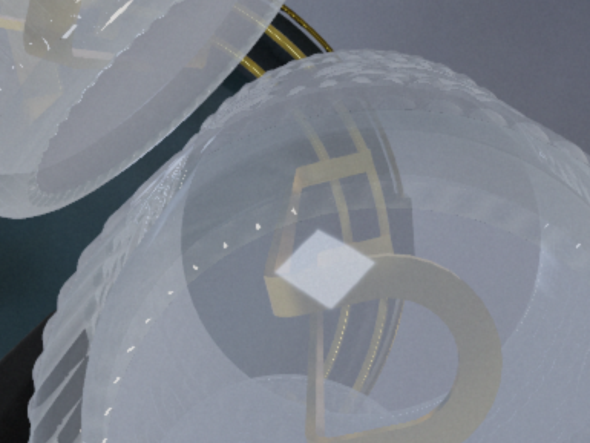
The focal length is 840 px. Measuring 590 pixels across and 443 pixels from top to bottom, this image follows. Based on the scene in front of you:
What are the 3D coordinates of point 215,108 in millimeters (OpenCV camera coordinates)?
(-25, -36, 272)

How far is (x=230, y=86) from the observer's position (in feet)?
0.89

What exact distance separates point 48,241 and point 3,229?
0.01m

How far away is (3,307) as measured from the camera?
28.6 centimetres

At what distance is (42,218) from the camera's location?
28.0 centimetres

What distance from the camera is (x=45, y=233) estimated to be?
28.1cm

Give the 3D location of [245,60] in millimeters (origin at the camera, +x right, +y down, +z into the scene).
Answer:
(-14, -47, 248)

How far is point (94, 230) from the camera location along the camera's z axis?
0.28 meters

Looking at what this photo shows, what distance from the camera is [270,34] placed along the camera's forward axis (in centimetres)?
24.7

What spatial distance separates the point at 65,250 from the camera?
28.2cm

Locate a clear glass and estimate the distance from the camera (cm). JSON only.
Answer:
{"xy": [262, 365], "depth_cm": 7.8}

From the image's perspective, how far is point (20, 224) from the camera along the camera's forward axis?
0.921 feet
